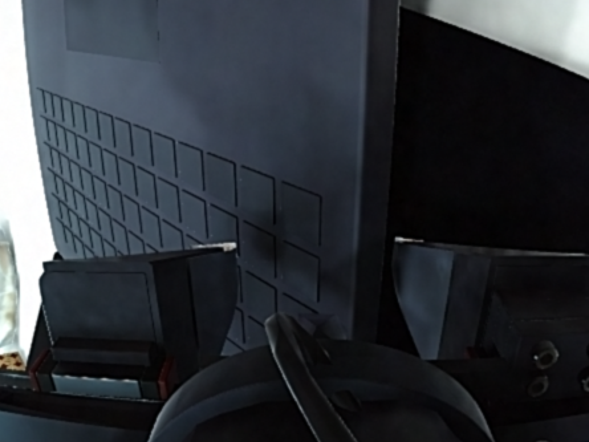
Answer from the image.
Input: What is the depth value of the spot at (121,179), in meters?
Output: 0.268
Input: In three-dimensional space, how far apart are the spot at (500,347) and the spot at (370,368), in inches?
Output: 1.8
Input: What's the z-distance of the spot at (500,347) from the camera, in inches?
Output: 4.0
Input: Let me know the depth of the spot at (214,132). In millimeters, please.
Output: 191
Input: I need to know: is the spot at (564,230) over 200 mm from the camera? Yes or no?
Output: No.
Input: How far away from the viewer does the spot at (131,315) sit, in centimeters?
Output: 10.9
